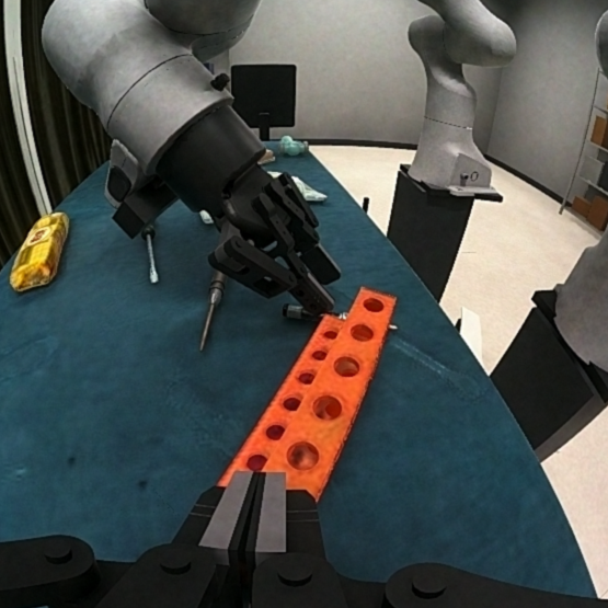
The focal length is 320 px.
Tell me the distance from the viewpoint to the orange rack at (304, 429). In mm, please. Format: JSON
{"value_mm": 127}
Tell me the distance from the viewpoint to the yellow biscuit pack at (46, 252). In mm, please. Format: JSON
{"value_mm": 306}
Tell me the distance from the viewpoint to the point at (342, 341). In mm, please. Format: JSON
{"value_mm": 166}
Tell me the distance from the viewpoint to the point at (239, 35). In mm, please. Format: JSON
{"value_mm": 196}
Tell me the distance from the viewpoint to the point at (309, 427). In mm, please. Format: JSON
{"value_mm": 128}
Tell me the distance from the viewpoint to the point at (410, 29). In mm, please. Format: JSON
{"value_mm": 478}
